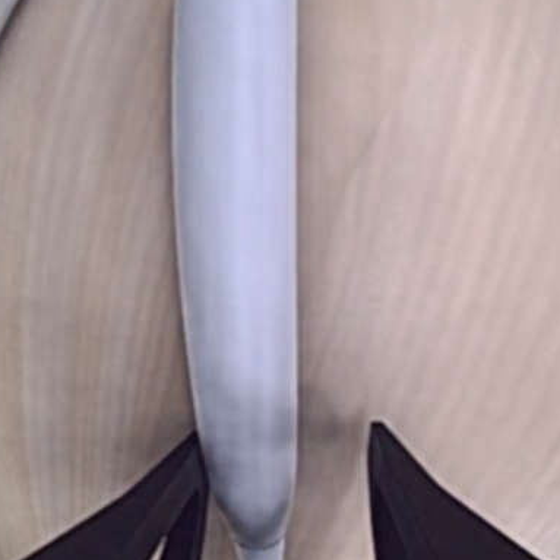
Could you tell me how far apart the spot at pixel x=117, y=287 and the spot at pixel x=95, y=132 really are (cm)?
Answer:
4.0 cm.
I want to know how far the spot at pixel x=366, y=440 is from the camera. Give it in cm.
Answer:
11.1 cm.
Tell me the distance between the camera and the spot at pixel x=16, y=361. Give it in cm.
Answer:
11.1 cm.
Is the spot at pixel x=95, y=132 at less than 6 cm from the camera? Write 1 for yes and 0 for no.
Answer:
0
Quick sanity check: the spot at pixel x=281, y=250 more than 4.4 cm out from the camera? Write 1 for yes and 0 for no.
Answer:
1
Does the gap between the lens and the spot at pixel x=518, y=106 exceed 4.5 cm? Write 1 for yes and 0 for no.
Answer:
1
What's the distance to the spot at pixel x=418, y=263 from the camera position (cm)?
Answer:
9.9 cm.
